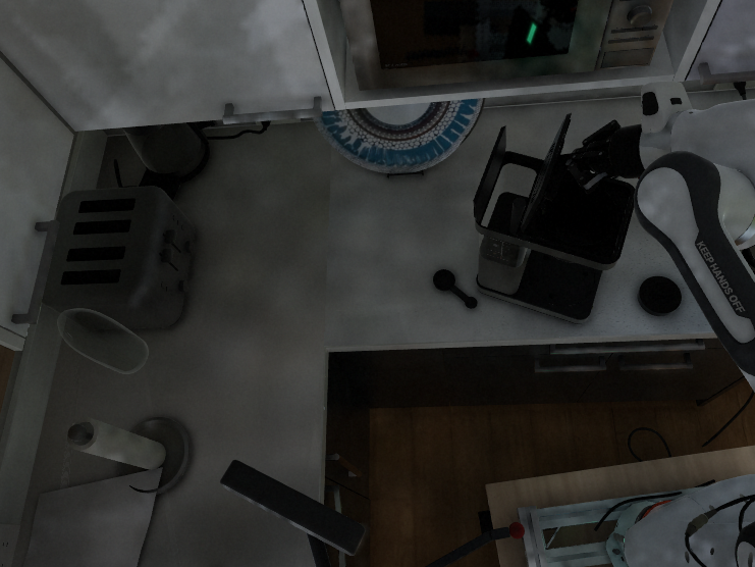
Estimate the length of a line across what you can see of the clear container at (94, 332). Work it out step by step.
True span ≈ 9.6 cm
Opposite edges: (90, 359), (113, 319)
Apparent span = √((113 − 90)² + (359 − 319)²) = 46 px
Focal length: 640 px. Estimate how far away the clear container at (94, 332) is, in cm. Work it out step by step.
Distance = focal length × true span / apparent span = 640 × 9.6 / 46 = 133.6 cm
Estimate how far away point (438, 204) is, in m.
1.578
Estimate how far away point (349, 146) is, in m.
1.600
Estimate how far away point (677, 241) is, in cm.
70.1
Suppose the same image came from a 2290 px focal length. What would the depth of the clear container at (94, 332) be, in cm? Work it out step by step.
Distance = focal length × true span / apparent span = 2290 × 9.6 / 46 = 477.9 cm
